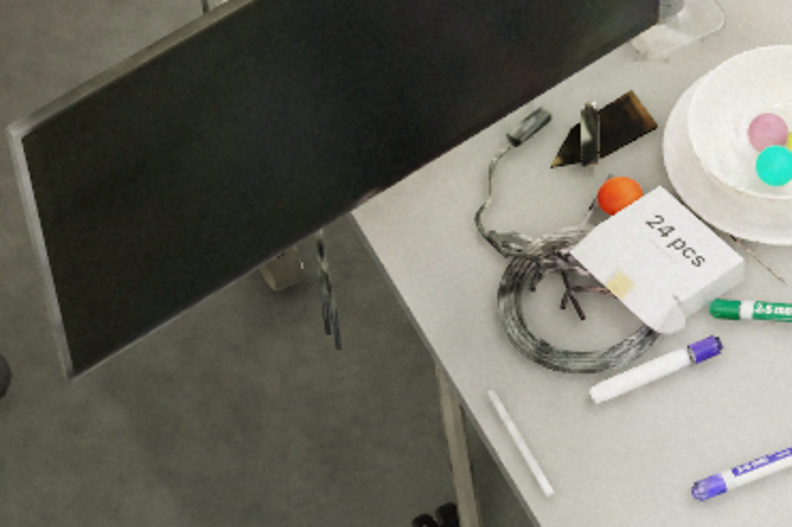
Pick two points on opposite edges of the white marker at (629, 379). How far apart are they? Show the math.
Physical size ≈ 9.6 cm
Edges: (591, 396), (687, 355)
Apparent size = √((687 - 591)² + (396 - 355)²) = 104 px
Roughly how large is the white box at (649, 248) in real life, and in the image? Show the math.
Physical size ≈ 12.2 cm
Edges: (615, 214), (705, 304)
Apparent size = √((705 - 615)² + (304 - 214)²) = 127 px
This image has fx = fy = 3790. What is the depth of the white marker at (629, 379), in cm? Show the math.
Depth = focal length × physical size / apparent size = 3790 × 9.6 / 104 = 349.8 cm
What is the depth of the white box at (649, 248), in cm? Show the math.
Depth = focal length × physical size / apparent size = 3790 × 12.2 / 127 = 364.1 cm
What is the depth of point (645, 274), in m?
3.499
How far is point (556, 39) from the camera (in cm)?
342.1
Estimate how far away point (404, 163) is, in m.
3.405
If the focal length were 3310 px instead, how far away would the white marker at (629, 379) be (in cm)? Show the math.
Depth = focal length × physical size / apparent size = 3310 × 9.6 / 104 = 305.5 cm
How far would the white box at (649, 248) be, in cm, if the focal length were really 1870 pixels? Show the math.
Depth = focal length × physical size / apparent size = 1870 × 12.2 / 127 = 179.6 cm
